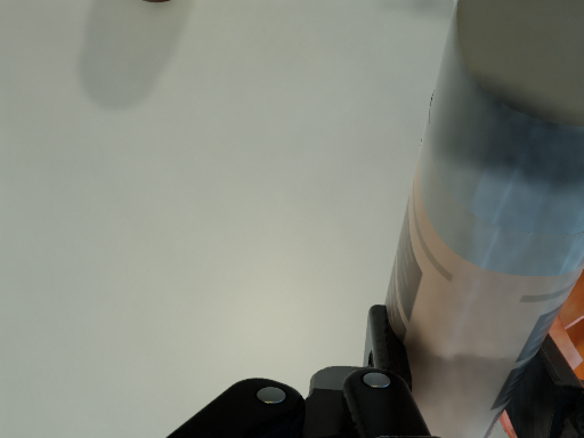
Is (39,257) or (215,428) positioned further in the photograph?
(39,257)

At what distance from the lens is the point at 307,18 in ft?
1.030

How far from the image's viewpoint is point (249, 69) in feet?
1.049

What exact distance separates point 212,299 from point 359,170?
9.0 centimetres

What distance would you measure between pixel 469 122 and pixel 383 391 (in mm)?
49

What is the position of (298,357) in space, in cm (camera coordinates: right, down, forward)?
(0.3, 6.2, 31.4)

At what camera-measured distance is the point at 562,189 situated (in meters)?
0.098

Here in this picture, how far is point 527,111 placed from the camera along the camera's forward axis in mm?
92

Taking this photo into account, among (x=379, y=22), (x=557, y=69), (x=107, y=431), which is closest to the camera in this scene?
(x=557, y=69)

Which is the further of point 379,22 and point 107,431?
point 107,431

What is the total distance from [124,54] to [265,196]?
9.7 cm

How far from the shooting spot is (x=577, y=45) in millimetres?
102

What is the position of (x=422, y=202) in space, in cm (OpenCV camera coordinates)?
(2.3, -0.3, 12.3)

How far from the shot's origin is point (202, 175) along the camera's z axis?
0.324 meters

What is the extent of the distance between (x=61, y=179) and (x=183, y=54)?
0.085 meters

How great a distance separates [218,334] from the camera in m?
0.322

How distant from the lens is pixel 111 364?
0.333m
